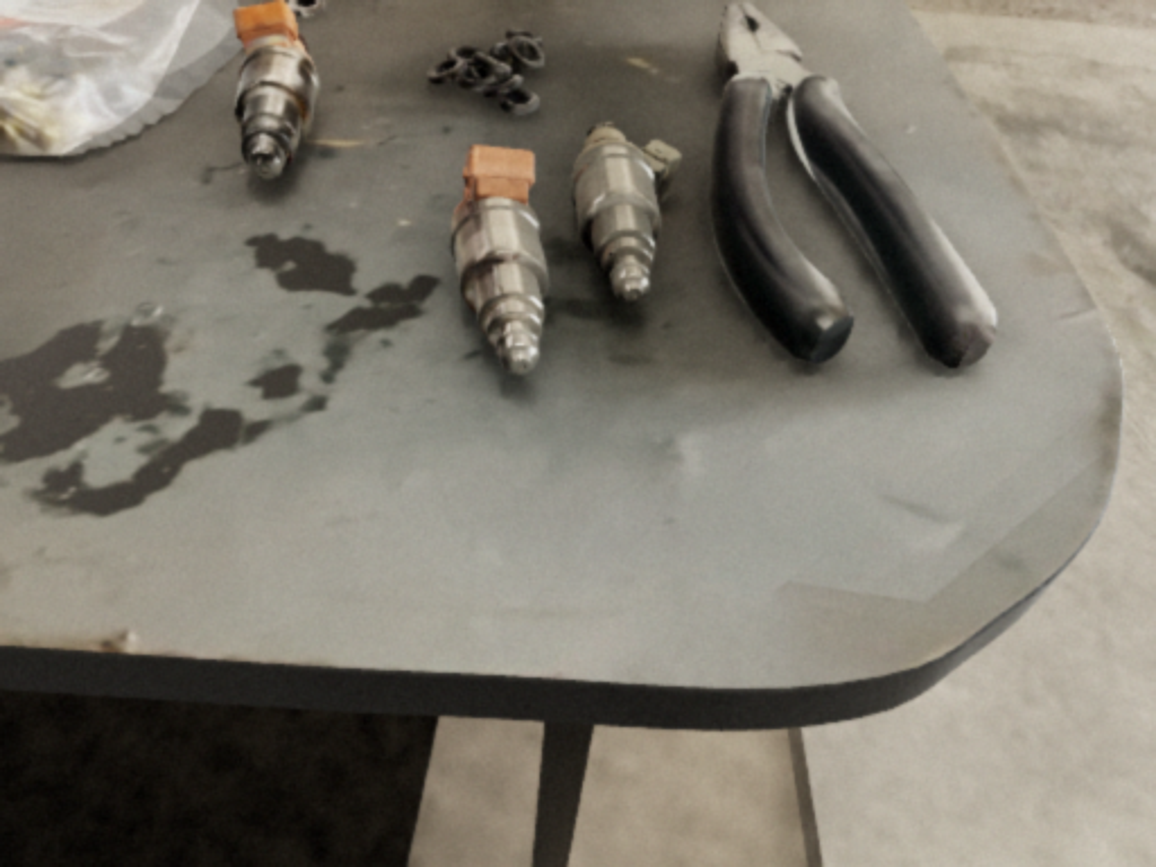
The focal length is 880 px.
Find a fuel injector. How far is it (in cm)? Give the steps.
Position in the image: (479, 226)
Edges: (456, 265), (543, 253)
Apparent size = sqrt((543 - 456)**2 + (265 - 253)**2) = 88 px
Real size ~ 2.2 cm
Depth = focal length * real size / apparent size = 880 * 2.2 / 88 = 22.0 cm
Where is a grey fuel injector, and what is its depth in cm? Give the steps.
Position in the image: (601, 172)
Edges: (573, 201), (661, 222)
Apparent size = sqrt((661 - 573)**2 + (222 - 201)**2) = 90 px
Real size ~ 2.6 cm
Depth = focal length * real size / apparent size = 880 * 2.6 / 90 = 25.4 cm
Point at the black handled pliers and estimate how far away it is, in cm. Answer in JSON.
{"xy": [832, 136], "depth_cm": 27.3}
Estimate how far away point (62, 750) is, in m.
1.066
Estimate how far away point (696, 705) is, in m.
0.171
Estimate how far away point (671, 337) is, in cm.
23.3
